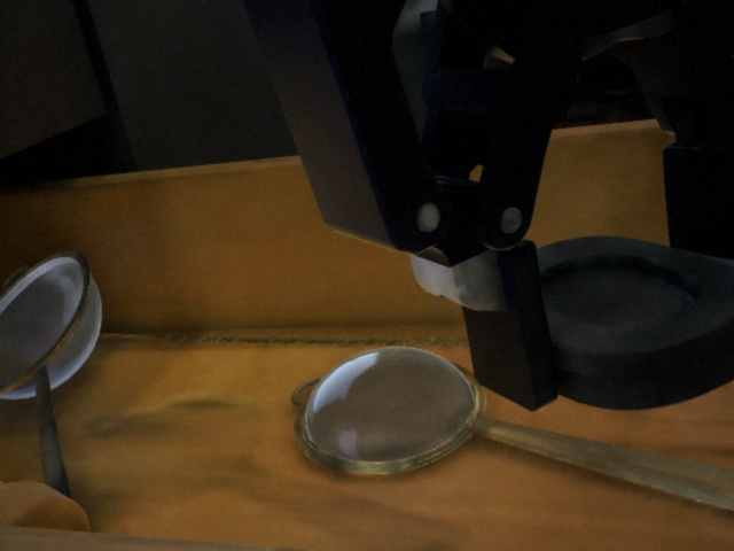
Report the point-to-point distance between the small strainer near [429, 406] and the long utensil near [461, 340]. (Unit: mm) About 75 millimetres
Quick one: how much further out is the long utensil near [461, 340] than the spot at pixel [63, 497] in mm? About 107 millimetres
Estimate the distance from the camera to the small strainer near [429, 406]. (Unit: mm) About 293 millimetres
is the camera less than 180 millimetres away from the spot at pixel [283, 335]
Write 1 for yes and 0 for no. 0
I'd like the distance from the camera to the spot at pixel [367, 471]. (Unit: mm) About 288 millimetres
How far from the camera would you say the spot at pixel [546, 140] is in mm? About 156 millimetres
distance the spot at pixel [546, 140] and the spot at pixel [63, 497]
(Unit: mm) About 187 millimetres
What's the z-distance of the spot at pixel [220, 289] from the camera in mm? About 419 millimetres
